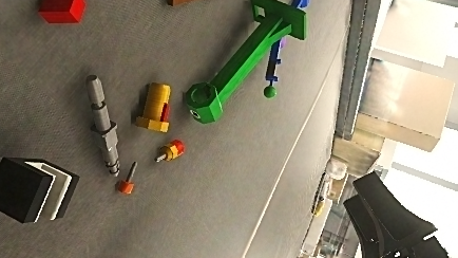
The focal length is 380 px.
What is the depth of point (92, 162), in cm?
30.3
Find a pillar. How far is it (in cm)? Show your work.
Location: (277, 24)
Edges: (208, 122), (285, 3)
Span in pixels = sqrt((285 - 208)^2 + (122 - 3)^2) = 142 px
Physical span: about 16.8 cm
Depth = focal length * physical span / span in pixels = 380 * 16.8 / 142 = 45.0 cm
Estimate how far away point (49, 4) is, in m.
0.21
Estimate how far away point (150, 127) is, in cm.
32.5
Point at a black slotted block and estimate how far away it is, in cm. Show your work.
Location: (18, 190)
Edges: (11, 217), (37, 158)
Span in pixels = sqrt((37 - 11)^2 + (217 - 158)^2) = 64 px
Physical span: about 3.6 cm
Depth = focal length * physical span / span in pixels = 380 * 3.6 / 64 = 21.4 cm
